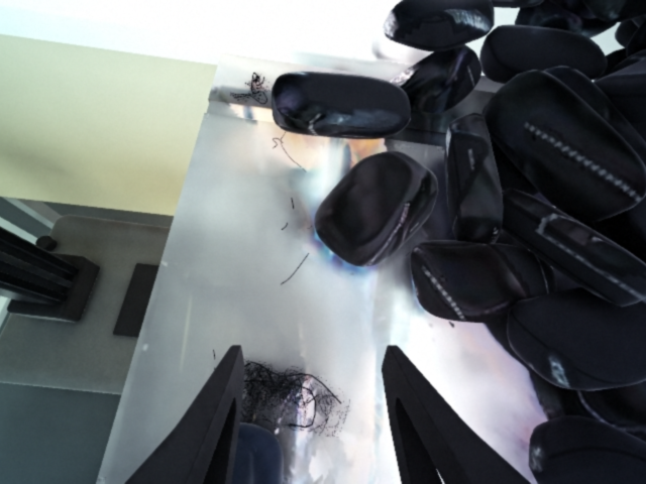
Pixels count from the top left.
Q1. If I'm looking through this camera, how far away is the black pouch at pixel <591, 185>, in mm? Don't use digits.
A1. Two hundred forty-eight millimetres

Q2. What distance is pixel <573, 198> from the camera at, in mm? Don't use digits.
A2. Two hundred sixty-six millimetres

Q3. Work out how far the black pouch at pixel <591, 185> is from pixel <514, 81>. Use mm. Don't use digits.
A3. One hundred ten millimetres

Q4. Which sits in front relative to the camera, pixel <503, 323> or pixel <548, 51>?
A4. Pixel <503, 323>

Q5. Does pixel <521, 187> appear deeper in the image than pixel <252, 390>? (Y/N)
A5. Y

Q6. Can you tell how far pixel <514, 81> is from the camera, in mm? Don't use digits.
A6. Two hundred seventy-seven millimetres

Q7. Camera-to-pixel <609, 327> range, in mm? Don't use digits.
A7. Two hundred thirty-nine millimetres

